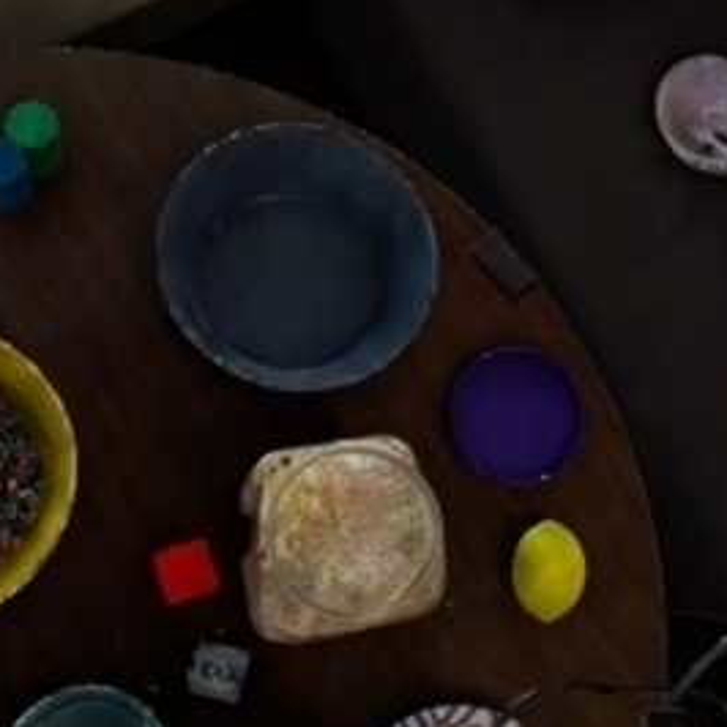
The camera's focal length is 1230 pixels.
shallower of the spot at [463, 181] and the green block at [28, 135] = the green block at [28, 135]
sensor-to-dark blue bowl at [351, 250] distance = 0.836 metres
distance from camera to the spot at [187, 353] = 0.806 metres
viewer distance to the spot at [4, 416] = 0.748 metres
